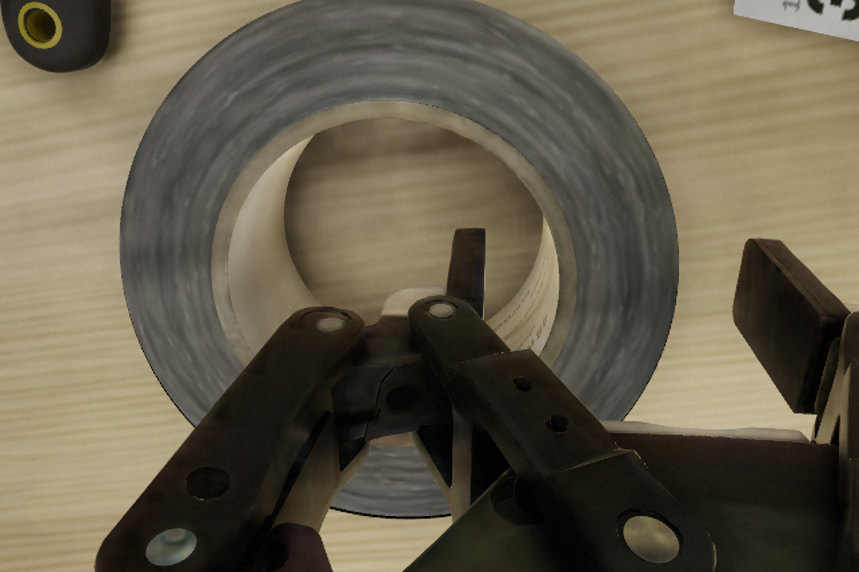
> How far to the left or right of where the gripper is pointing is pixel x=311, y=155 in inches? No need to be exact. Answer in JSON. Use signs: + is right.
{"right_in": -3}
